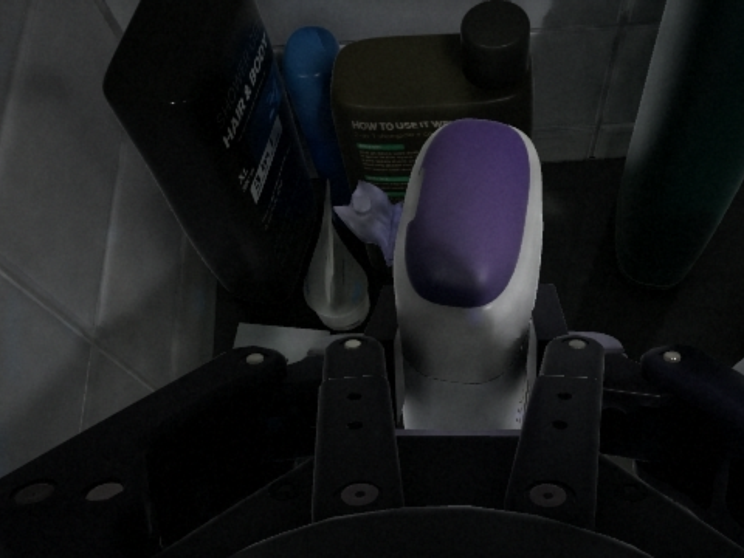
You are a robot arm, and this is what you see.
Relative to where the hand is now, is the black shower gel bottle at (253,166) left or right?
left
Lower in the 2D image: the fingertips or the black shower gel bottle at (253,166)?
the fingertips
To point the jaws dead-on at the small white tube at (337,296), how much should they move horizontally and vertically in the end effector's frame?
left 63 mm / down 46 mm
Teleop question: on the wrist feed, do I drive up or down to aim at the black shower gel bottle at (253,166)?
up
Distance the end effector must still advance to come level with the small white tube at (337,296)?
approx. 134 mm
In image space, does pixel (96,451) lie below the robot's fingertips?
yes
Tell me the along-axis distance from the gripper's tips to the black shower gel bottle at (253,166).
approx. 125 mm
